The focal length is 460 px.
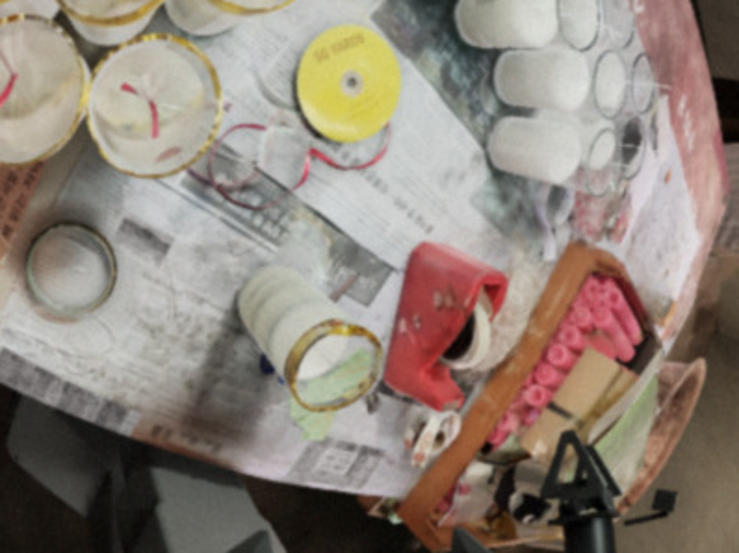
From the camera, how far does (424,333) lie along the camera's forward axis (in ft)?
1.76

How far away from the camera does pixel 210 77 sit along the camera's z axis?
23.0 centimetres

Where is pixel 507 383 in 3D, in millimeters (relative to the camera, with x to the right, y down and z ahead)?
(221, 176, 711)

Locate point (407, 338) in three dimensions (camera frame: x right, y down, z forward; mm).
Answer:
(46, 77, 562)

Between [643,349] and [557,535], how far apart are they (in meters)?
0.42

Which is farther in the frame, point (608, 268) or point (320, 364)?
point (608, 268)

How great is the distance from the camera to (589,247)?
0.72 metres

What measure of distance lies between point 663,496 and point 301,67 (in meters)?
0.56

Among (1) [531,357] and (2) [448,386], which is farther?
(1) [531,357]

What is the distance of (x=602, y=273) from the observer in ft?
2.27

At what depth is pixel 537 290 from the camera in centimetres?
73.9

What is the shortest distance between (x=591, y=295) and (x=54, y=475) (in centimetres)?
109.3

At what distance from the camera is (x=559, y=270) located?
0.74m

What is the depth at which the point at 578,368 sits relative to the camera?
696 mm

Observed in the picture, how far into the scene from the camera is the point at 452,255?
525 millimetres

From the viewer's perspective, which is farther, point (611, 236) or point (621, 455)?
point (611, 236)

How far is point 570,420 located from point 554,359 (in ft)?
0.34
